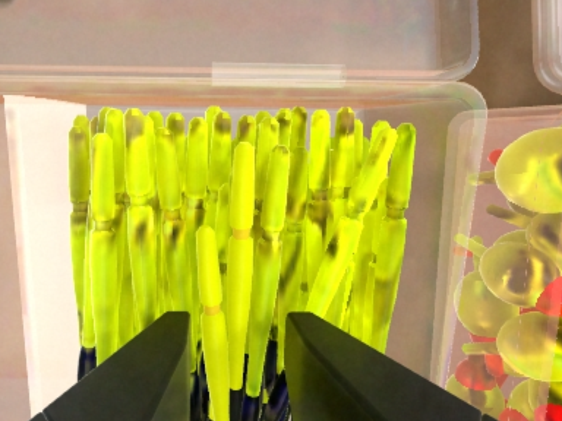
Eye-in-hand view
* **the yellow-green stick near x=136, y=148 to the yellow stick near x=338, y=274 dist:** 39mm
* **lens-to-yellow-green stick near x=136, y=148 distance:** 69mm
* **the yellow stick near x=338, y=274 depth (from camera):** 80mm
